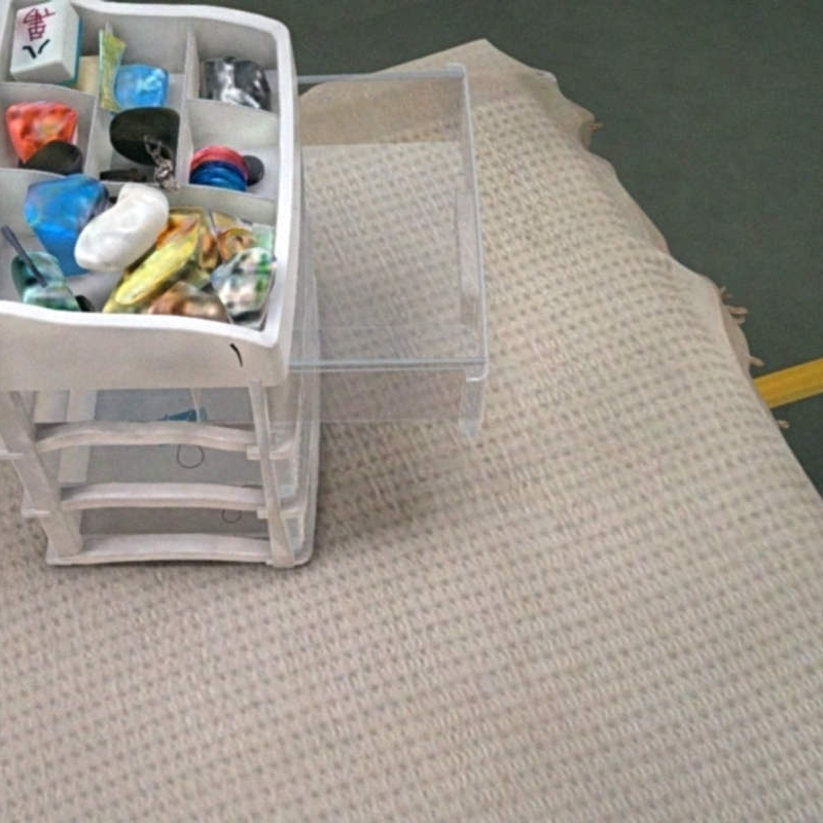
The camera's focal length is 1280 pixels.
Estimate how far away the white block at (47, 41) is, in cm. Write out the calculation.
Actual size ≈ 3.3 cm
Edge pixels: (14, 39), (80, 44)
Apparent size = √((80 − 14)² + (44 − 39)²) = 66 px
Depth = focal length × actual size / apparent size = 1280 × 3.3 / 66 = 64.0 cm
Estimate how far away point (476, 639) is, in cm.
71.0
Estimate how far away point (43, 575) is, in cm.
75.3
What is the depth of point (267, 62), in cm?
69.3
